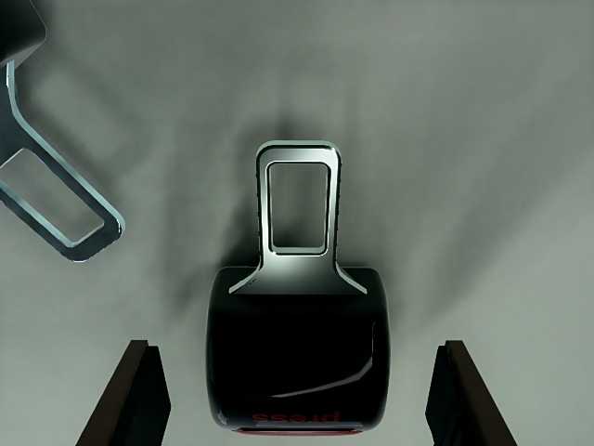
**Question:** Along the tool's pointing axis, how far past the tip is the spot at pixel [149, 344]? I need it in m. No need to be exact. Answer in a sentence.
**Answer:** In the gripper's forward direction, the gap from the tips to the spot at pixel [149, 344] measures 0.02 m.

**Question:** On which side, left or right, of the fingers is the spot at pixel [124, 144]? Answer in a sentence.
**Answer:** To bring the tool in line with the spot at pixel [124, 144], nudge it left.

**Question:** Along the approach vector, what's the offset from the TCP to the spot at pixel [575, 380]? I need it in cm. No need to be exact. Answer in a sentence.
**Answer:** To be level with the spot at pixel [575, 380], the gripper must still advance 2 cm.

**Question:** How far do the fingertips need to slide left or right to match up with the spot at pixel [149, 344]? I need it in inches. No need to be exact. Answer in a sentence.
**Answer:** The off-center distance of the spot at pixel [149, 344] from the gripper centerline is 2 in to the left.

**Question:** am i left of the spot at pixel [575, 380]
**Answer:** yes

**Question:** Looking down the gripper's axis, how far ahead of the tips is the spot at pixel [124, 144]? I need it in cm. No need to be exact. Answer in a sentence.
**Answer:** Depth-wise, along the approach, the spot at pixel [124, 144] lies in front of the fingers by 2 cm.

